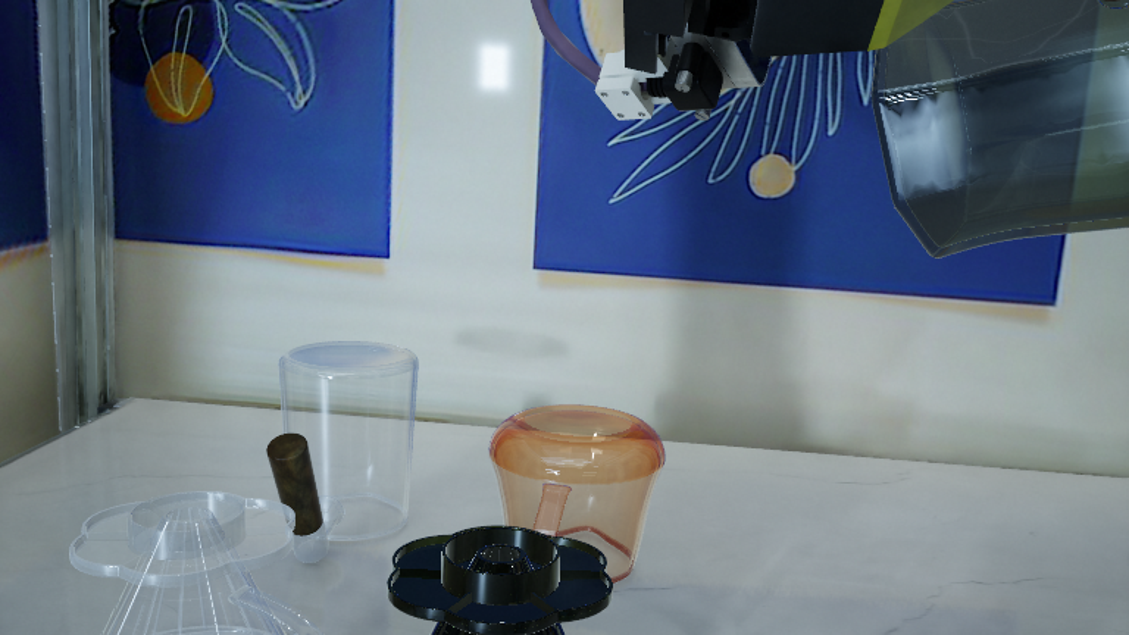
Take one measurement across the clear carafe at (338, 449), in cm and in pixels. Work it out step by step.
Physical span ≈ 12.8 cm
Edges: (332, 540), (347, 341)
Apparent span = sqrt((347 - 332)^2 + (540 - 341)^2) = 200 px
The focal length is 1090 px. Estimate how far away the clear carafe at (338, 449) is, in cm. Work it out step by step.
Distance = focal length * physical span / apparent span = 1090 * 12.8 / 200 = 69.8 cm
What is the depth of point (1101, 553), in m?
0.711
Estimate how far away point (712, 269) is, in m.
0.898
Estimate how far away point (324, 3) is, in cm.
90.4
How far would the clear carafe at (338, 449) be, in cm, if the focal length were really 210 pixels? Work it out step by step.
Distance = focal length * physical span / apparent span = 210 * 12.8 / 200 = 13.4 cm
